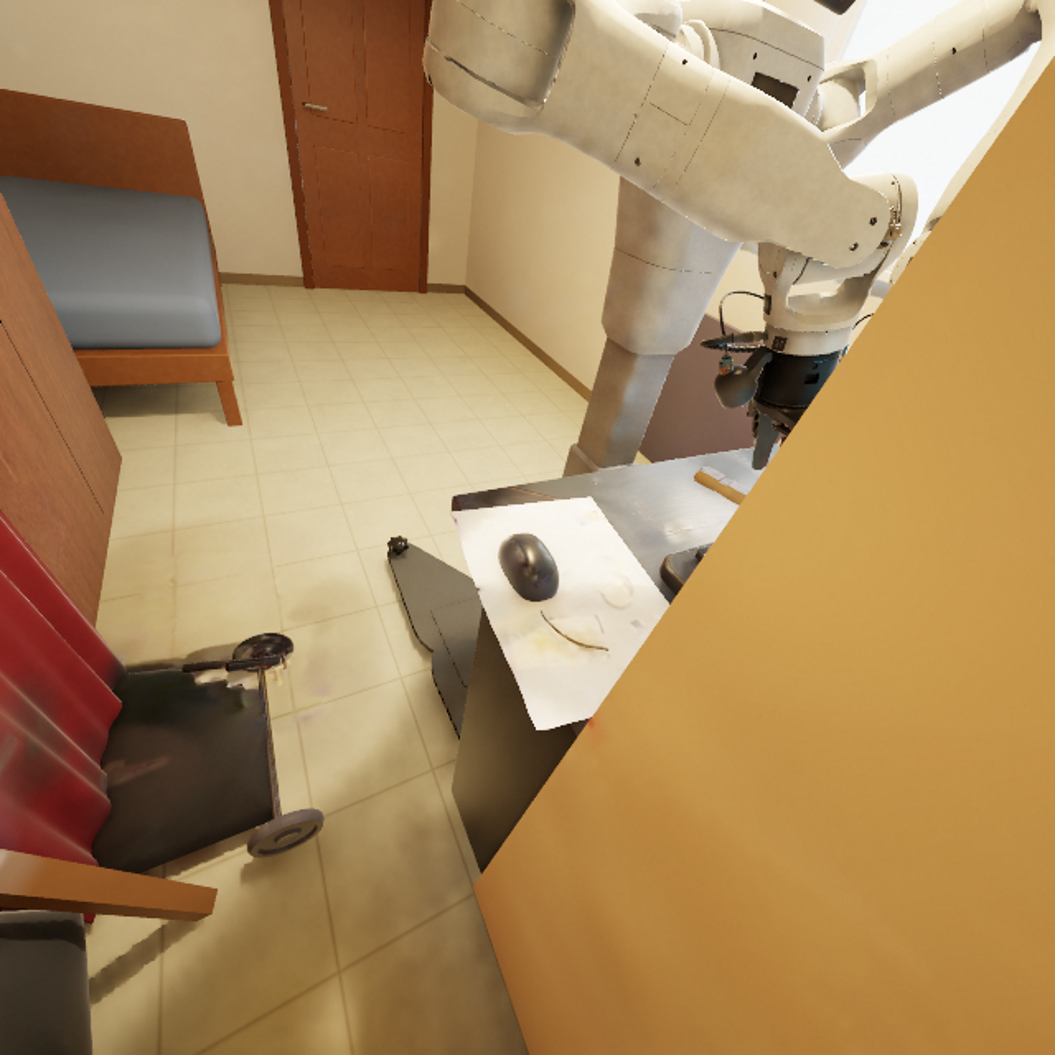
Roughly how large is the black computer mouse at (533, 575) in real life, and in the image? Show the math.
Actual size ≈ 8.6 cm
Endpoints: (513, 534), (545, 599)
Apparent size = √((545 − 513)² + (599 − 534)²) = 72 px
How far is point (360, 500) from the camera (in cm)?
173.4
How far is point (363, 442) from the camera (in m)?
2.023
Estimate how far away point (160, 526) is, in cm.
147.5
